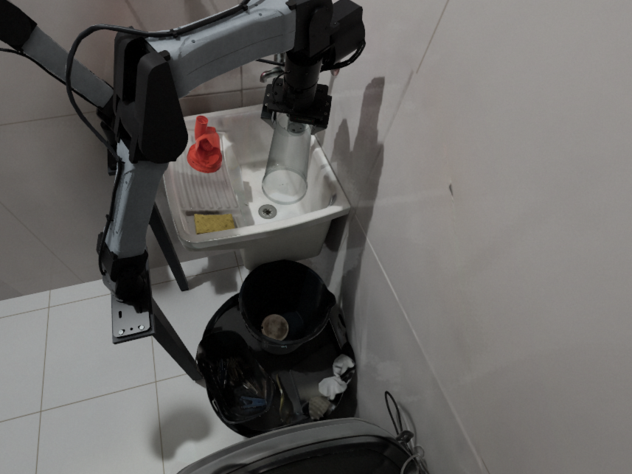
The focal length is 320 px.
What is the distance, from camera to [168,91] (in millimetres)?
345

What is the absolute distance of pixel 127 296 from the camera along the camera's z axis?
575 millimetres

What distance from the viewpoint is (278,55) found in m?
0.678

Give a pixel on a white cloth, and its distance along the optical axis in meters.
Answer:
(328, 384), 0.947 meters

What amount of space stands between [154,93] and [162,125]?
41 millimetres

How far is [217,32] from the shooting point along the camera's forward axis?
0.368 m

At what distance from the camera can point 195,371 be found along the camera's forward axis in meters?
1.233

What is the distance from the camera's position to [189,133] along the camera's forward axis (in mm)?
975

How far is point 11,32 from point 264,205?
0.762 m

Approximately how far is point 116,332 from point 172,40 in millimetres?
501

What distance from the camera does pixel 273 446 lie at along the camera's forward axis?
575mm

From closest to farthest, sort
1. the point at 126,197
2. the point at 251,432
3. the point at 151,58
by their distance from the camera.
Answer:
the point at 151,58 < the point at 126,197 < the point at 251,432

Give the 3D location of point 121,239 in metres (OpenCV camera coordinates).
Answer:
(-0.312, 0.003, 0.470)

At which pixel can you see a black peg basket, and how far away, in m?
(229, 413), 0.905 m

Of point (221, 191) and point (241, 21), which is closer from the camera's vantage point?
point (241, 21)

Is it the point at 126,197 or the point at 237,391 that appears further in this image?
the point at 237,391

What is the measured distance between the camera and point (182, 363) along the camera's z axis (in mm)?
1086

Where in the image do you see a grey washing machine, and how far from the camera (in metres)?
(321, 441), 0.586 metres

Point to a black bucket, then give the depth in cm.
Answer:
[307, 298], 106.3 cm

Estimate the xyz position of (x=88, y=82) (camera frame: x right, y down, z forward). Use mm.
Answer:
(-508, -346, 658)

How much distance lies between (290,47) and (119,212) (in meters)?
0.335
